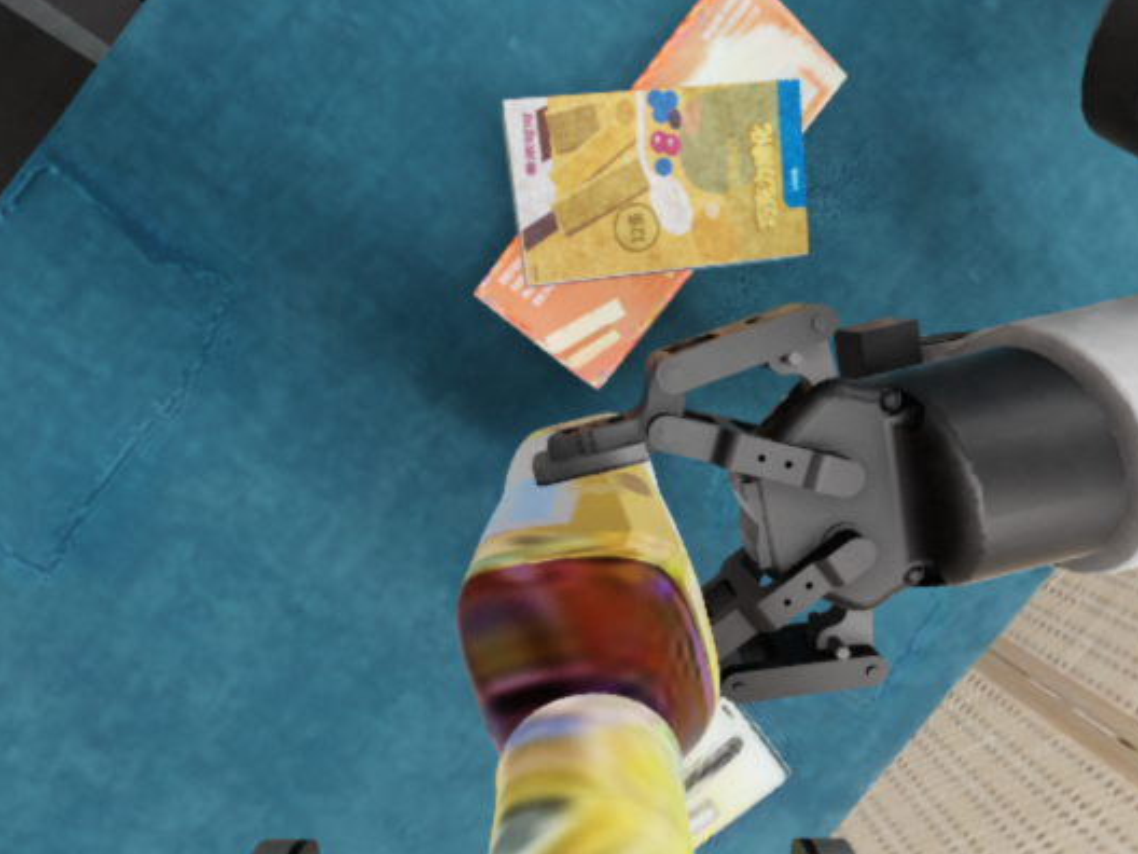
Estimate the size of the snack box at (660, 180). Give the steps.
Physical span ≈ 15.2 cm
Endpoints: (513, 194), (803, 168)
Span in pixels = √((803 − 513)² + (194 − 168)²) = 291 px
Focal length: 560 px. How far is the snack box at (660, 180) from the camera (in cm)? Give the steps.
Depth = focal length × physical span ÷ span in pixels = 560 × 15.2 ÷ 291 = 29.3 cm
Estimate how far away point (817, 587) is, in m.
0.185
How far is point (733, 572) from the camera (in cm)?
20.8
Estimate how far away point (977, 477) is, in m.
0.160
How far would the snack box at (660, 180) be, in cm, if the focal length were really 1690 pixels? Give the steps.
Depth = focal length × physical span ÷ span in pixels = 1690 × 15.2 ÷ 291 = 88.3 cm
